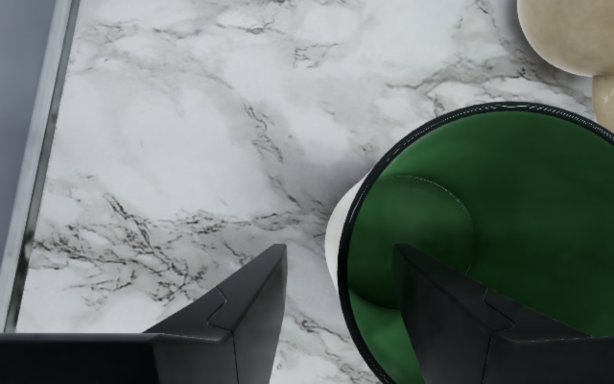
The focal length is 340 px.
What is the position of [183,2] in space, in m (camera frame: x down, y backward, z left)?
(-0.120, -0.217, 0.078)

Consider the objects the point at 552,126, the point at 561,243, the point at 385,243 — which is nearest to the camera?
the point at 552,126

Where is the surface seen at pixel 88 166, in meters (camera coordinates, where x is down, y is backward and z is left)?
(-0.016, -0.215, 0.138)

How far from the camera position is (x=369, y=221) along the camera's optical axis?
20.8cm

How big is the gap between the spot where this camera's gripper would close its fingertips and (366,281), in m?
0.108

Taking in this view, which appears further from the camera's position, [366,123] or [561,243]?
[366,123]

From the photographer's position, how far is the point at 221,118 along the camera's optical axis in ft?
0.711

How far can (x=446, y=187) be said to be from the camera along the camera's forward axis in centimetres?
20.7

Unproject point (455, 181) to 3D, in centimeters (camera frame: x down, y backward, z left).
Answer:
(-0.6, -19.4, -8.4)

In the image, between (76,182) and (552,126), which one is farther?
(76,182)

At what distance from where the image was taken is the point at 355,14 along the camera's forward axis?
8.59 inches

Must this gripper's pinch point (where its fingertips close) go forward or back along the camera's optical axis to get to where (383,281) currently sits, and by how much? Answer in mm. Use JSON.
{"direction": "forward", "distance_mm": 99}

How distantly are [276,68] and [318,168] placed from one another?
0.226 feet

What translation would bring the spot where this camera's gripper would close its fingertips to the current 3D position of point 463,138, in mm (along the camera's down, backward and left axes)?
(-42, -20, -49)

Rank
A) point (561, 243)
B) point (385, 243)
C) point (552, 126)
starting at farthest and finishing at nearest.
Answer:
point (385, 243) > point (561, 243) > point (552, 126)

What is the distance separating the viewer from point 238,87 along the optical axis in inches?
8.54

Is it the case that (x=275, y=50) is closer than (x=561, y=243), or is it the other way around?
(x=561, y=243)

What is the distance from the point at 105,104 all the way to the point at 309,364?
20.9cm

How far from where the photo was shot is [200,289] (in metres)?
0.215

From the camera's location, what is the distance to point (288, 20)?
0.218 m

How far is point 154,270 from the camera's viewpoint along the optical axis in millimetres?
215

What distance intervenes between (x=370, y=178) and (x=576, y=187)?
0.086 meters

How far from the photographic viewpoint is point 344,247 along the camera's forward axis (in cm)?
10.0

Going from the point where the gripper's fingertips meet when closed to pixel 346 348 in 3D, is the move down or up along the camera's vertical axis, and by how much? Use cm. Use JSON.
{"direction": "down", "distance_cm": 7.7}

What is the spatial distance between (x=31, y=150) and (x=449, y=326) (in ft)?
0.900

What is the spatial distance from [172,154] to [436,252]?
176mm

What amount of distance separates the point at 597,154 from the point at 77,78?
0.267 m
